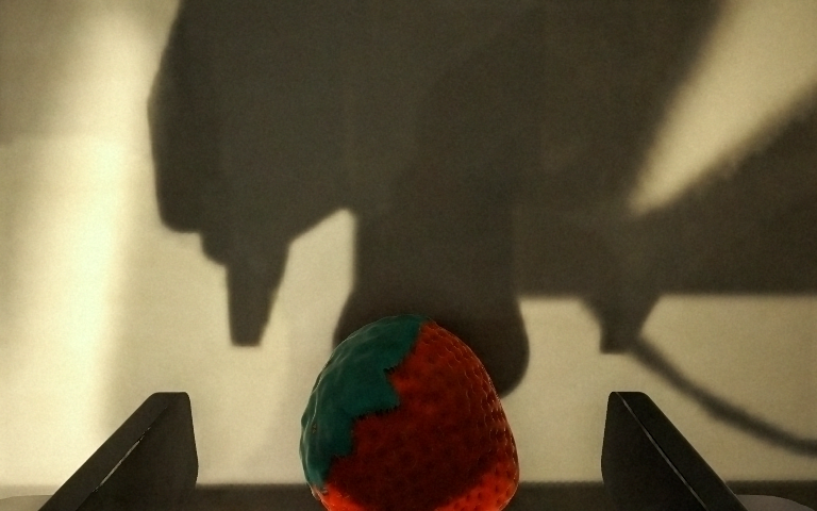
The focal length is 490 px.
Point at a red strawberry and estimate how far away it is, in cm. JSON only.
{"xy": [395, 406], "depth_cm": 8.8}
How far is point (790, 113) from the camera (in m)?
0.109
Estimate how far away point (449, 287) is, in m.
0.119
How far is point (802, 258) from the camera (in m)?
0.116
